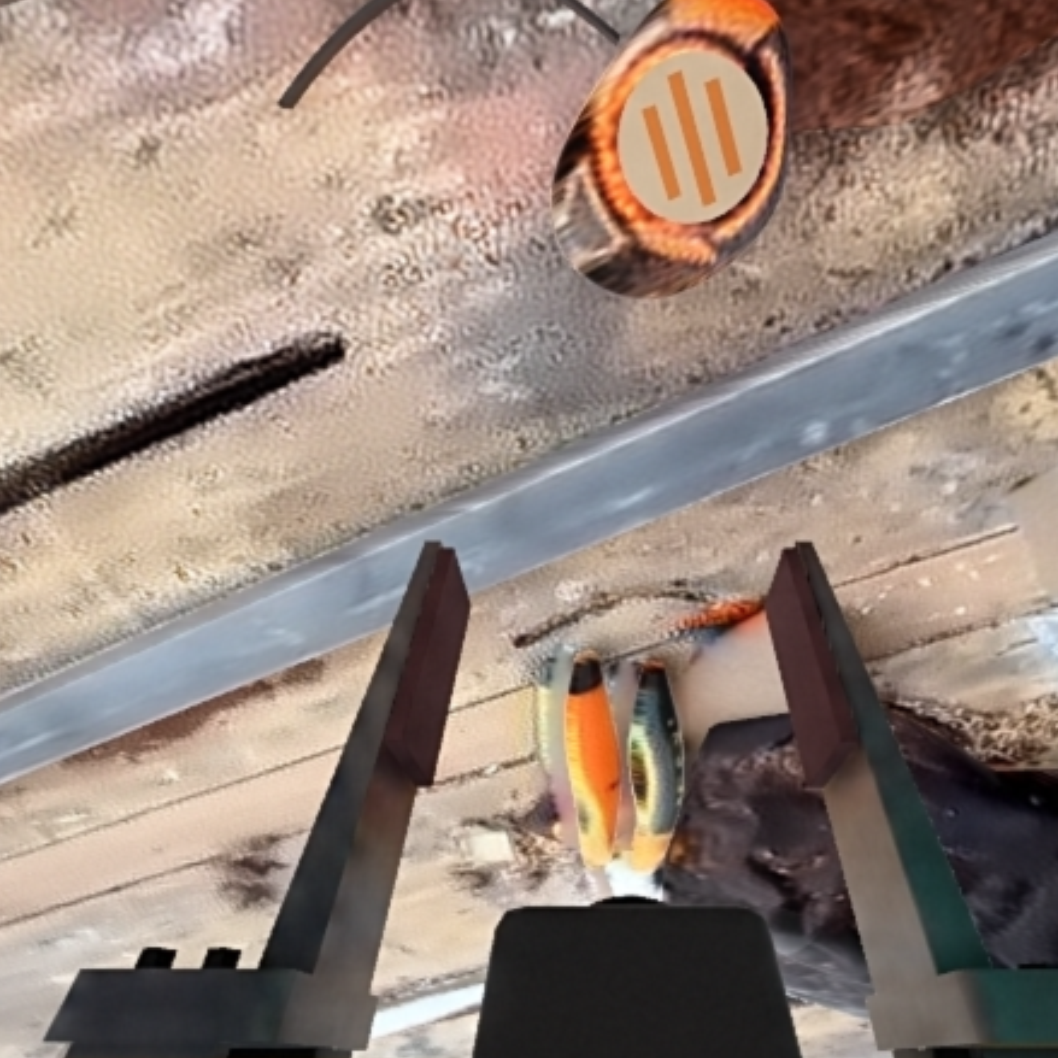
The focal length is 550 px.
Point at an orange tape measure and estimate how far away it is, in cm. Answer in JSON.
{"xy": [721, 116], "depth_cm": 15.2}
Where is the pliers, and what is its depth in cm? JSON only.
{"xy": [659, 815], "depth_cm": 28.0}
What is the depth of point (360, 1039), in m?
0.08
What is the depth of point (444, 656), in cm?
11.4
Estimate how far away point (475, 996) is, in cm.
37.0
